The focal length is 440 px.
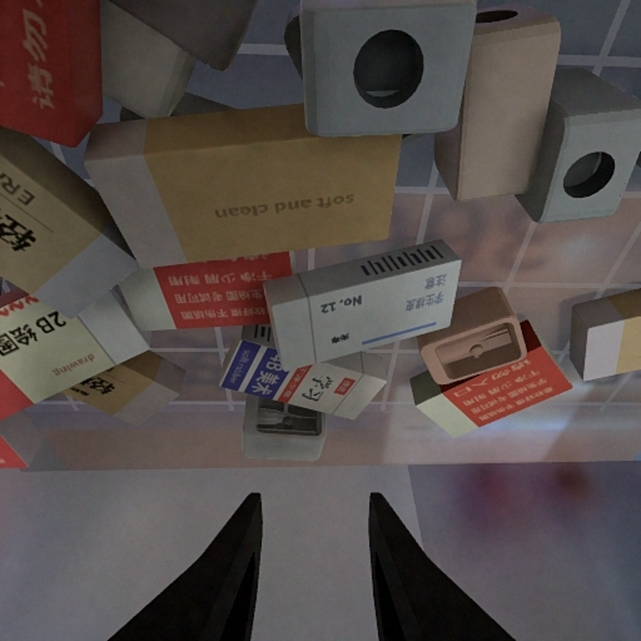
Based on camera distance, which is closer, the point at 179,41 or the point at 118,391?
the point at 179,41

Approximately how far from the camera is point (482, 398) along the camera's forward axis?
0.474 feet

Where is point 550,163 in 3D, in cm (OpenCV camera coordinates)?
(4.0, -2.7, 7.6)

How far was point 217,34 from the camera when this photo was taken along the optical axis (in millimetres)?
66

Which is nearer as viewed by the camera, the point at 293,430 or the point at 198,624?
the point at 198,624

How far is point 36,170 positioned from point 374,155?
0.061 m

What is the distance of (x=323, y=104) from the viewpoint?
54 millimetres

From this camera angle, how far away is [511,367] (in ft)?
0.440

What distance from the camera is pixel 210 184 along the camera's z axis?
75 mm

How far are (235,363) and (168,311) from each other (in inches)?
1.07

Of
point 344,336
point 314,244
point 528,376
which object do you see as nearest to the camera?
point 314,244

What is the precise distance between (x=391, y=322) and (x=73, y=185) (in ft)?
0.257

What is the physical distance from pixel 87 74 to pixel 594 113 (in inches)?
3.08

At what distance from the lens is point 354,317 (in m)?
0.111

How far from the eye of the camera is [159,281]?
10.8cm

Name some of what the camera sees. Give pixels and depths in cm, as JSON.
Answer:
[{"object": "pink sharpener", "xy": [492, 328], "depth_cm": 12.7}, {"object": "beige eraser", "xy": [194, 205], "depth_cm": 7.8}, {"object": "grey sharpener", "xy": [594, 170], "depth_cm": 7.9}]

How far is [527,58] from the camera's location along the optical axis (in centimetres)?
6.9

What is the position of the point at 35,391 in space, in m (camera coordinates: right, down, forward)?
(-0.075, 0.019, 0.116)
